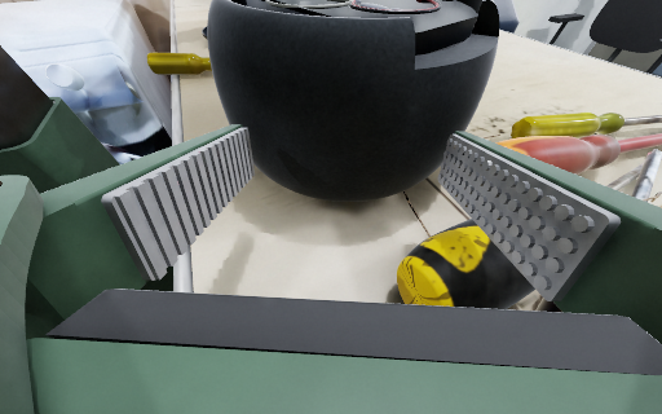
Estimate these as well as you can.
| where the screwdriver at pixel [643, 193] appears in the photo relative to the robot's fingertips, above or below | below |
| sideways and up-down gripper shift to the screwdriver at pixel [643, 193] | 18.3 centimetres to the right; 3.1 centimetres down |
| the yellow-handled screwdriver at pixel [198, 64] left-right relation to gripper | left |
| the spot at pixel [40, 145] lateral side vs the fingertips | left |
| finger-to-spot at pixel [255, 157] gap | 5.2 centimetres |
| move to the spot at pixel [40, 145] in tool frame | 37.7 centimetres to the left; 4.3 centimetres down; 15.4 centimetres forward |
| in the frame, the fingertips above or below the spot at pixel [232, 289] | above |
